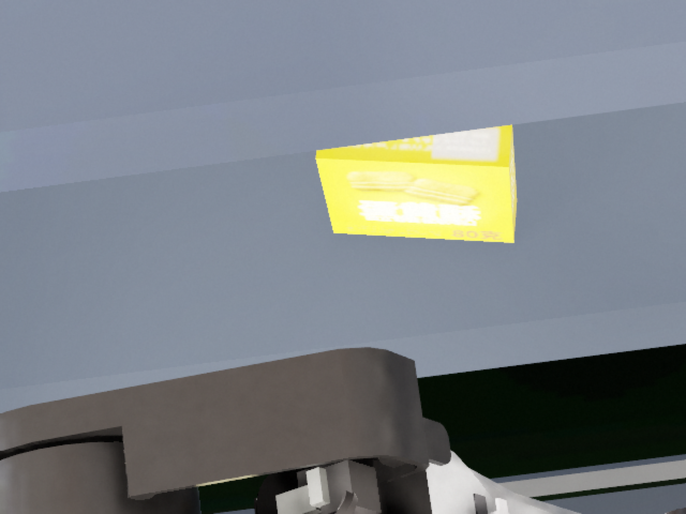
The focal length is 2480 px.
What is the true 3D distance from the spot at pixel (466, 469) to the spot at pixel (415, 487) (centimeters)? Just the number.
2.3
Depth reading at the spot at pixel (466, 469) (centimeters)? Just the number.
65.3
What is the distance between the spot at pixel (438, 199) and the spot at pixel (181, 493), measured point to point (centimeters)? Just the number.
41.4
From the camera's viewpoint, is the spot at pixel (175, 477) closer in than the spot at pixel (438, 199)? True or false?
True
